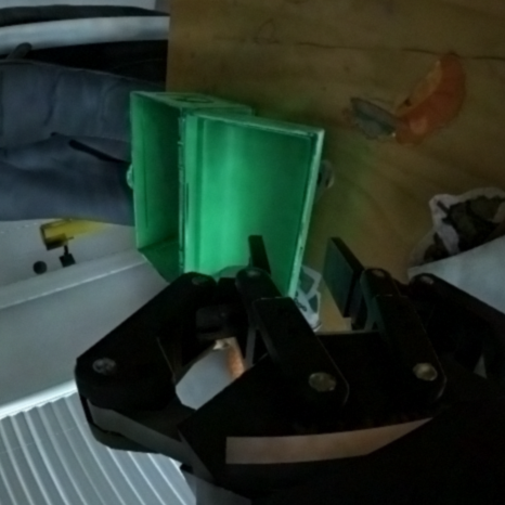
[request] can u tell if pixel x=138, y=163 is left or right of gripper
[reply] left
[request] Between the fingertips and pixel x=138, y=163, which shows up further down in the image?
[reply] the fingertips
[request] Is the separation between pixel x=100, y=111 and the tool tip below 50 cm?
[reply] yes
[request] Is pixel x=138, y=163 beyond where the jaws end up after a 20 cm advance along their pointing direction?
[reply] no
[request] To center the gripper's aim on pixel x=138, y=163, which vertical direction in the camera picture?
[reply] up
